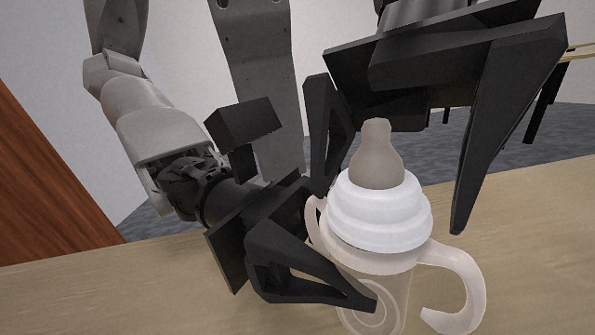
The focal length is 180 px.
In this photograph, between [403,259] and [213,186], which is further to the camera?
[213,186]

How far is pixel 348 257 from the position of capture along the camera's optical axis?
8.5cm

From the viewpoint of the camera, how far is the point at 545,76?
0.216ft

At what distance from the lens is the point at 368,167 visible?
7.9 cm

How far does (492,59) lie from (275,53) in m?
0.542

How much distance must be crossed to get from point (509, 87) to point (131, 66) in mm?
611

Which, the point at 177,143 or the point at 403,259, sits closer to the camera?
the point at 403,259

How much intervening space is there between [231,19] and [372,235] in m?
0.541

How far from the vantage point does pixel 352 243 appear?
83 mm

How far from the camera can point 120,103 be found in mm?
289

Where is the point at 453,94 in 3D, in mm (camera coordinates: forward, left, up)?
(126, -106, 50)

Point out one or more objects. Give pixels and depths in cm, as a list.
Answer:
- white collar (408, 221): 7.7 cm

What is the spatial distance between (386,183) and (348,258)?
39 millimetres

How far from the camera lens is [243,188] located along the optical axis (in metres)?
0.169

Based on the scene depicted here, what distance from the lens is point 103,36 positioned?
1.377 ft

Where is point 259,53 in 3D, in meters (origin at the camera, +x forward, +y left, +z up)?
(0.508, 0.104, 0.313)

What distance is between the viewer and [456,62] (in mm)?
88
